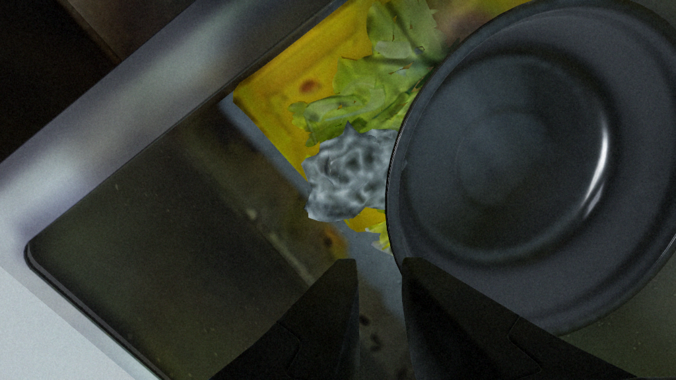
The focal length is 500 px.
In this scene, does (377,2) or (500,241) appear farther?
(500,241)

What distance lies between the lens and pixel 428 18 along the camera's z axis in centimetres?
35.2

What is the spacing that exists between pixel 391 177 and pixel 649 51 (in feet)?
0.632

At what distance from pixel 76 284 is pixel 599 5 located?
30.6cm

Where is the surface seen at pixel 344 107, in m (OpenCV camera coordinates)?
(0.005, -0.061, 0.367)

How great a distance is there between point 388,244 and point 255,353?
0.350m

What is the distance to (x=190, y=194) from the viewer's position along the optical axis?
0.330m

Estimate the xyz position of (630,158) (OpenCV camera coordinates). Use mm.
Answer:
(227, -25, 388)

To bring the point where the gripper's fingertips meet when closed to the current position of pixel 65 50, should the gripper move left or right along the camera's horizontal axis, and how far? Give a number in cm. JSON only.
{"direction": "left", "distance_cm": 17.2}

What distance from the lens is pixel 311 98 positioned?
36.6 cm

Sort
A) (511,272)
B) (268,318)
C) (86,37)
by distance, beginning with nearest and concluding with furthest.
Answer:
1. (268,318)
2. (86,37)
3. (511,272)

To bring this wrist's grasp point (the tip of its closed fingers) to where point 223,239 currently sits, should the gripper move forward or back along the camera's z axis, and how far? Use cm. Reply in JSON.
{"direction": "forward", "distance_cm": 22.3}

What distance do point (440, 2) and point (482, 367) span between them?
333 millimetres

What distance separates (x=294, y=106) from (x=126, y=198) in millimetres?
147

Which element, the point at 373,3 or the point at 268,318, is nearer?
the point at 268,318

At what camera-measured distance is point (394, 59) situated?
0.359m

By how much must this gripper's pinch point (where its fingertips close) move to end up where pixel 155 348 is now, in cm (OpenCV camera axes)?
(-8.4, 4.6, 9.8)

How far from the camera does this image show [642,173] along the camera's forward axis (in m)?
0.382

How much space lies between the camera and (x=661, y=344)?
1.117 ft

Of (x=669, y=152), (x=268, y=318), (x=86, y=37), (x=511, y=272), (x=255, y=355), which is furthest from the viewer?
(x=511, y=272)

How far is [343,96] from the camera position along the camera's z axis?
0.364 metres

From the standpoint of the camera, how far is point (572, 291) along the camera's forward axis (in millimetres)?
381

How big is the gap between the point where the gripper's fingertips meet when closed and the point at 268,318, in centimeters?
22.2

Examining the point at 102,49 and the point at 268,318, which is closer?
the point at 268,318

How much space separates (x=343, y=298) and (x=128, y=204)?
20.6cm

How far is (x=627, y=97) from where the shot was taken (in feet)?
1.216

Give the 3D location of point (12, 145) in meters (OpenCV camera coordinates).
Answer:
(-0.131, -0.018, 0.201)
